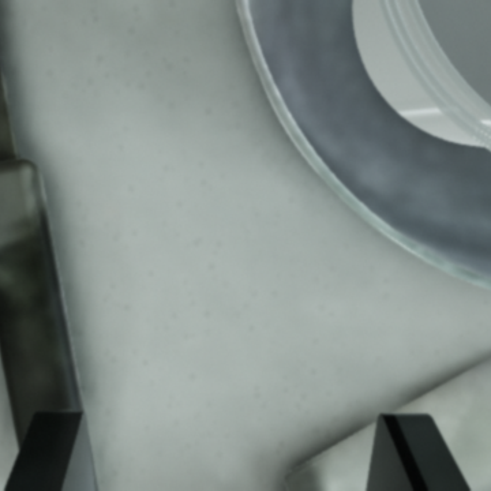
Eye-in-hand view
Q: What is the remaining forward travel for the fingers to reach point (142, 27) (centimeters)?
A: 14.1 cm forward.
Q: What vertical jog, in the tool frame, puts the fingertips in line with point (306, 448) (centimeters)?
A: Move the gripper 8.9 cm down.
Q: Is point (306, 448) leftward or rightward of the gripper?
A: I'd say right.
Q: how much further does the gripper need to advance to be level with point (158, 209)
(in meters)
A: Around 0.121 m forward.
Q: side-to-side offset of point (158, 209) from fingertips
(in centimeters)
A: Probably 2.0 cm to the left.
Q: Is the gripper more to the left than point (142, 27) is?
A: No
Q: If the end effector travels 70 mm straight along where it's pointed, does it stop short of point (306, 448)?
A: Yes
